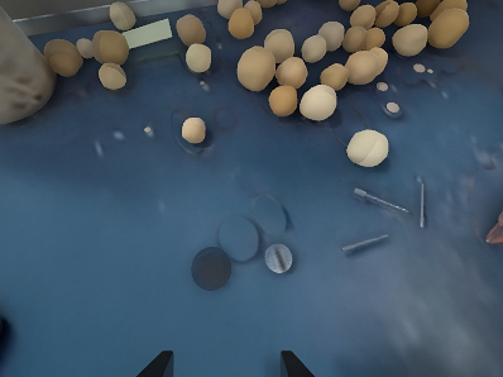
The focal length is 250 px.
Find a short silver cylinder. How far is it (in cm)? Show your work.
Location: (279, 254)
Edges: (278, 244), (278, 272)
Apparent size = 272 - 244 = 28 px
Actual size ≈ 1.9 cm
Depth = focal length * actual size / apparent size = 250 * 1.9 / 28 = 17.0 cm
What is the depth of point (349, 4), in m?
0.295
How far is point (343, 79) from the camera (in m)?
0.236
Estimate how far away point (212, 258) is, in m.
0.186
